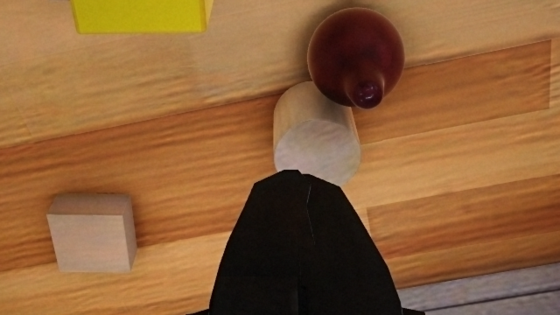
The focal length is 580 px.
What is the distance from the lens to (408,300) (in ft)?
0.852

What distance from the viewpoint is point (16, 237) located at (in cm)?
24.8

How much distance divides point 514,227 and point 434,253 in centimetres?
3.5

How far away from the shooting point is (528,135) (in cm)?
22.4

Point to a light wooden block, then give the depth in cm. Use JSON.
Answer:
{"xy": [100, 232], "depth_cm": 22.8}

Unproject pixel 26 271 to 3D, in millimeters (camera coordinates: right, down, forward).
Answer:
(-112, 51, 259)

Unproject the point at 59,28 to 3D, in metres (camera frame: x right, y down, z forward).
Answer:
(-0.076, -0.044, 0.200)

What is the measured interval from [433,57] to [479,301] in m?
0.111

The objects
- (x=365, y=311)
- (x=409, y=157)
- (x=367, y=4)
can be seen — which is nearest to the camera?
(x=365, y=311)

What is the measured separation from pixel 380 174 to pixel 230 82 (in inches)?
2.78

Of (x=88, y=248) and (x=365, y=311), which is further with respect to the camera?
(x=88, y=248)

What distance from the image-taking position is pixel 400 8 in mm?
198

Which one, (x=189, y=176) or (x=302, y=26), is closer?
(x=302, y=26)

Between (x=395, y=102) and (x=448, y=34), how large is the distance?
3.1 cm

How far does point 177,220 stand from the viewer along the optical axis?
0.244m

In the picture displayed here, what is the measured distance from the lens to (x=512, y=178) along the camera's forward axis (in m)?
0.235

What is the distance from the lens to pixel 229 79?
21.1cm

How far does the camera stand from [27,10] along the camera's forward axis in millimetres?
197
